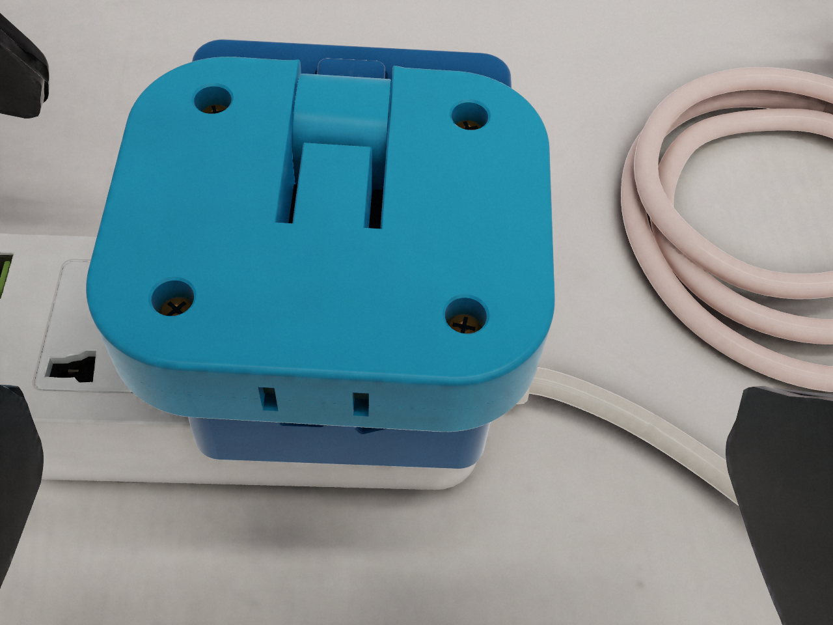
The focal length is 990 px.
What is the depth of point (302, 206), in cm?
14.3
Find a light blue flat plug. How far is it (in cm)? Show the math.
Pixel: (375, 282)
Opposite edges: (98, 229), (553, 256)
Span in the image = sqrt((553 - 98)^2 + (256 - 229)^2) = 456 px
Actual span ≈ 6.4 cm
Distance from the camera = focal length * actual span / span in the image = 990 * 6.4 / 456 = 13.9 cm
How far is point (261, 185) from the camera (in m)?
0.14
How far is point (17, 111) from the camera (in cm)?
22.1
